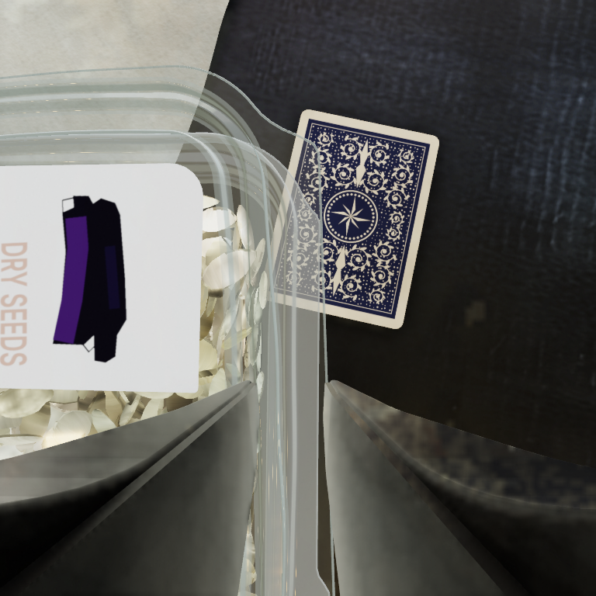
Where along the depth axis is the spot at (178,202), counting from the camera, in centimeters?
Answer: 10.6
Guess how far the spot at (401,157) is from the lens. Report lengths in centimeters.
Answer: 20.9
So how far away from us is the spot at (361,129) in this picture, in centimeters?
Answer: 21.1
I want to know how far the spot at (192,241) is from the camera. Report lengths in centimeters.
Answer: 10.5
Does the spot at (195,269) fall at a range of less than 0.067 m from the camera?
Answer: No.
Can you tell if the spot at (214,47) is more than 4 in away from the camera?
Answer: Yes.
